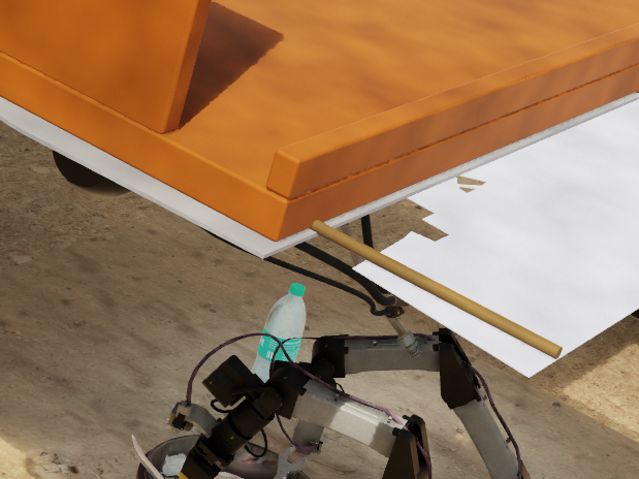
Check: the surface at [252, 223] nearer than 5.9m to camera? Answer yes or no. Yes.
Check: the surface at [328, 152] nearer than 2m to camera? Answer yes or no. No.
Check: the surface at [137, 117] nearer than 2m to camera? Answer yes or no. No.
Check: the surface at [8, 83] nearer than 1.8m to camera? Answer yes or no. No.
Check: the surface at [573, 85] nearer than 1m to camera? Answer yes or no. No.
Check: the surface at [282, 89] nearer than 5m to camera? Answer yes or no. Yes.
